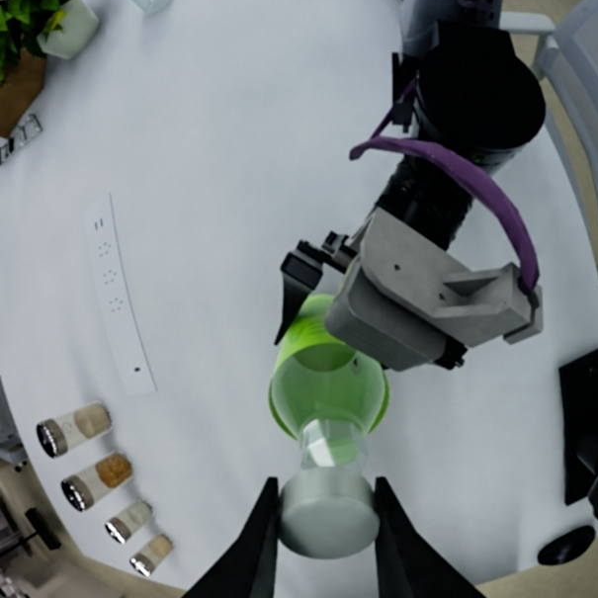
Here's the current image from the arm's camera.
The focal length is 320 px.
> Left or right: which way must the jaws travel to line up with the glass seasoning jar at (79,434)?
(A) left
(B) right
(A)
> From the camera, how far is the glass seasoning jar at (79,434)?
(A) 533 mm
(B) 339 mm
(B)
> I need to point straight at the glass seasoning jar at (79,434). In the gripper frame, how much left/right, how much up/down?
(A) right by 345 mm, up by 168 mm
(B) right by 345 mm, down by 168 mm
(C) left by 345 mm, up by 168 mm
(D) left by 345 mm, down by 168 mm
(D)
